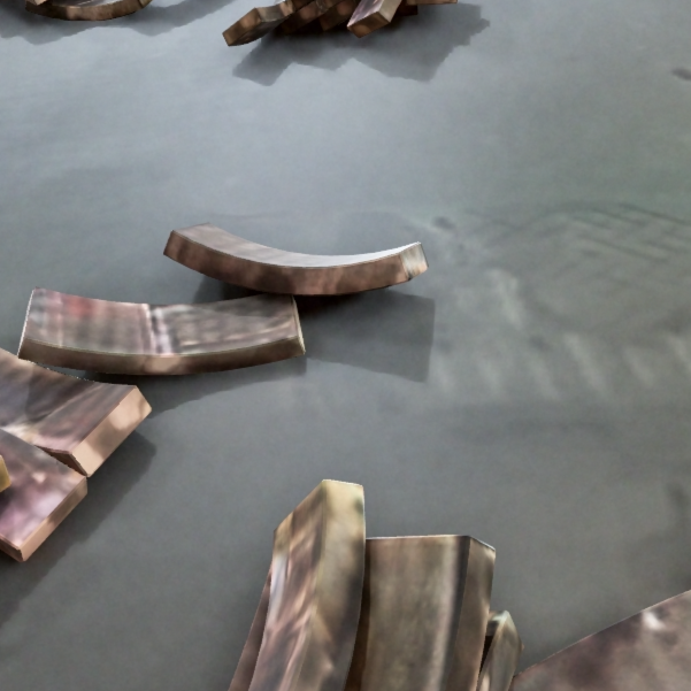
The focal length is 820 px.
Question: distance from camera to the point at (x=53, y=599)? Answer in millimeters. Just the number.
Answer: 151

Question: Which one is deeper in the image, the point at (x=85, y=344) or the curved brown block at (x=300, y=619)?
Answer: point at (x=85, y=344)

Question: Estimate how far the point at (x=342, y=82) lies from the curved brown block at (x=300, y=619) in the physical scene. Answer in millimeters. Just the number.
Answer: 234

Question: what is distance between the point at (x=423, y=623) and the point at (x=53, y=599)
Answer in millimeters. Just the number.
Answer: 77

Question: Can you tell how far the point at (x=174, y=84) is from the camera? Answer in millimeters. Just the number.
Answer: 320

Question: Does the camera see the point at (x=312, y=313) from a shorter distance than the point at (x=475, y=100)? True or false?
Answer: true

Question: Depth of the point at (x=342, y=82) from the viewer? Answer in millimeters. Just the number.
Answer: 305

